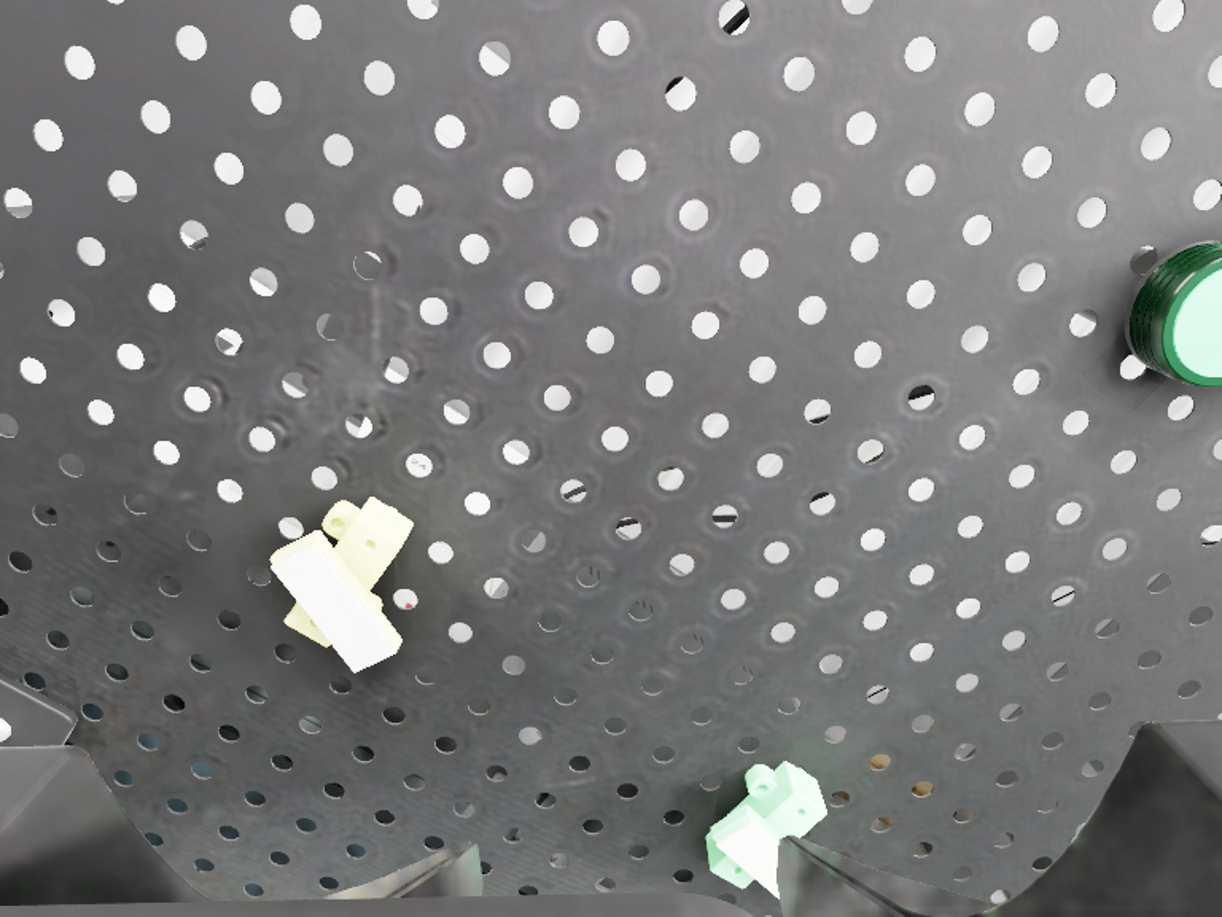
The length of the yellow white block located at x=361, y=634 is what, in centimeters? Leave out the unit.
3.3
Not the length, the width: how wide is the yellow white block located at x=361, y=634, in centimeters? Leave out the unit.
1.3
